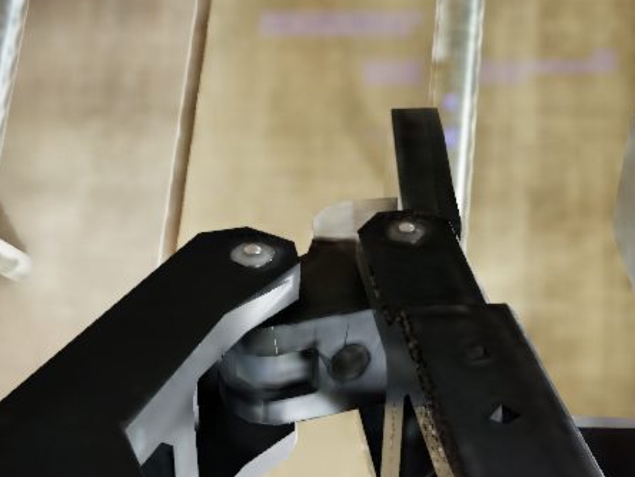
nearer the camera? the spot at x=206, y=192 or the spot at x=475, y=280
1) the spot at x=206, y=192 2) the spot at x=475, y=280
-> 2) the spot at x=475, y=280
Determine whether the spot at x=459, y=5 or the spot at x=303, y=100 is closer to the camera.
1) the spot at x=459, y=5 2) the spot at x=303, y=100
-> 1) the spot at x=459, y=5
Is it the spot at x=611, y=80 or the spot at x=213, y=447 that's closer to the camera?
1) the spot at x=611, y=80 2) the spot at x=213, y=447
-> 2) the spot at x=213, y=447
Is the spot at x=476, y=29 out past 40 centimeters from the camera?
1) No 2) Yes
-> 1) No
